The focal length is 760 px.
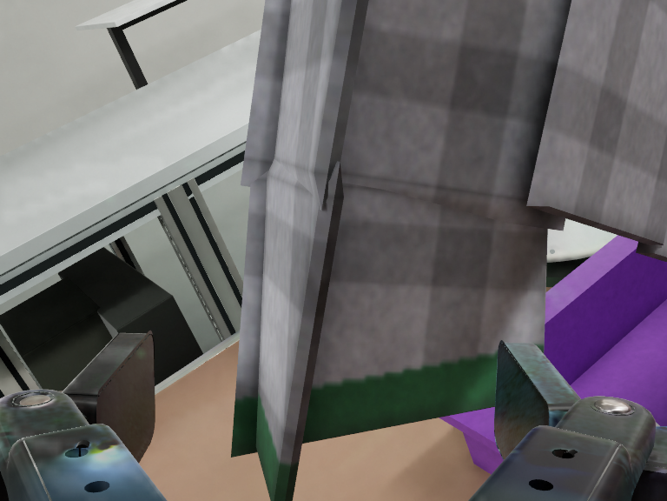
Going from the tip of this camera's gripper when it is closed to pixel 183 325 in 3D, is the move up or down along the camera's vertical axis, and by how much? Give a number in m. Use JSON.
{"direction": "down", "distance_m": 0.110}

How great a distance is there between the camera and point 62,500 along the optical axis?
0.073 meters

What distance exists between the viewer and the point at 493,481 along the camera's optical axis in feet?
0.256

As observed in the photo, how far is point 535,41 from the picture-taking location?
0.565 ft

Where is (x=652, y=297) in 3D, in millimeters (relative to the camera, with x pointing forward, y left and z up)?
(530, -223, -32)

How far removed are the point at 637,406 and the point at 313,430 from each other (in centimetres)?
8.8

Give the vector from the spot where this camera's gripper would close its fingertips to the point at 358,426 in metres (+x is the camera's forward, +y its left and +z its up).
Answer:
(0.020, -0.006, -0.015)

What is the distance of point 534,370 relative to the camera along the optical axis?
0.440 ft

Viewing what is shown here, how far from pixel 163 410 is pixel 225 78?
1.195 m

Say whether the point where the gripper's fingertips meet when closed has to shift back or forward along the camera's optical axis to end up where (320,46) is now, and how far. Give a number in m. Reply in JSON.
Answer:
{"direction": "back", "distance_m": 0.037}

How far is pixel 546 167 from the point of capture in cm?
17.2

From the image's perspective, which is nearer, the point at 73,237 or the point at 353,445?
the point at 353,445

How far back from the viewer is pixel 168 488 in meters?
0.557

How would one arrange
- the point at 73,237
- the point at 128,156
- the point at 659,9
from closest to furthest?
1. the point at 659,9
2. the point at 73,237
3. the point at 128,156

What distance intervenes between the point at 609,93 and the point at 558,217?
1.30 inches

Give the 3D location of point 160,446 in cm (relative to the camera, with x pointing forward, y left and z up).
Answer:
(60.3, 13.8, -15.6)

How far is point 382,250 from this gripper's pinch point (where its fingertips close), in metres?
0.033

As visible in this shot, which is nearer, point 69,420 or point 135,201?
point 69,420

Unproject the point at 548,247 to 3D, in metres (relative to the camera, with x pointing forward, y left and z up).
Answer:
(0.581, -0.165, 0.002)

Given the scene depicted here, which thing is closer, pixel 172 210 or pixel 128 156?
pixel 172 210

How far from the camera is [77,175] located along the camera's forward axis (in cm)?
142.7

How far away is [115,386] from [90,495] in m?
0.054

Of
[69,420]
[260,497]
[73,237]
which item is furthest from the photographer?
[73,237]

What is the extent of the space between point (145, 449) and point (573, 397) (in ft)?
0.270

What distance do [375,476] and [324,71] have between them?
0.414 meters

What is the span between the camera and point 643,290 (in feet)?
1.711

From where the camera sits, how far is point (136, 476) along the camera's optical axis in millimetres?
79
